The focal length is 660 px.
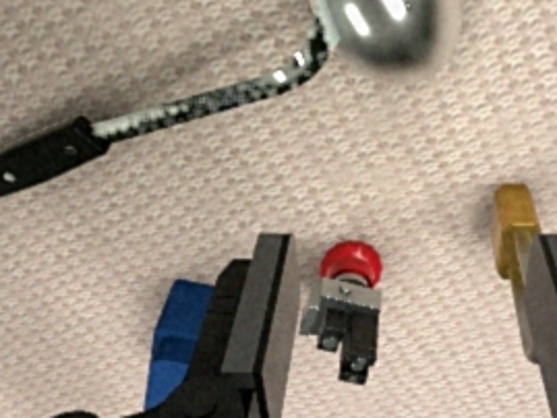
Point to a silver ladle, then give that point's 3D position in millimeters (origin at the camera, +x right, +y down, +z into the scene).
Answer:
(394, 38), at (44, -64, 239)

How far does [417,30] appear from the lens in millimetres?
238

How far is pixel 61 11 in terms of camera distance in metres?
0.292

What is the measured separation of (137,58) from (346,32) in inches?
4.06

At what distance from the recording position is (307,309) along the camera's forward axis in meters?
0.316

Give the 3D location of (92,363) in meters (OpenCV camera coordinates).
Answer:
(-0.109, 0.093, 0.438)

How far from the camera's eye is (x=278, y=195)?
1.099ft

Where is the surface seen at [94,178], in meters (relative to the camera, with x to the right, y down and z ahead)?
(-0.088, -0.016, 0.347)

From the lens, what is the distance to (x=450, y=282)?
0.354m

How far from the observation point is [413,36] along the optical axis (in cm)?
24.0

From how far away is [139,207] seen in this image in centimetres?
35.5

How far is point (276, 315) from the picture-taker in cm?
12.1

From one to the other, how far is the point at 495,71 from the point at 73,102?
7.55 inches

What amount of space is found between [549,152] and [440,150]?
5.2 cm
